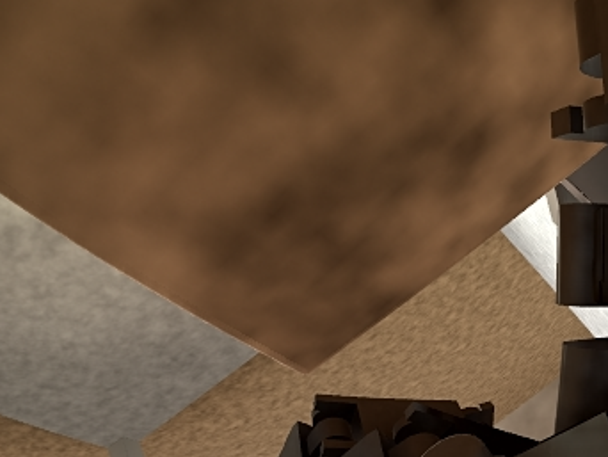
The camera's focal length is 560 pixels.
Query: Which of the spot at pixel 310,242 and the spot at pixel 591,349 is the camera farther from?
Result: The spot at pixel 310,242
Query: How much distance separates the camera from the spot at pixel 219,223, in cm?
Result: 17.6 centimeters
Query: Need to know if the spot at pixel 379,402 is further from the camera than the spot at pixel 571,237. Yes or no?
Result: Yes
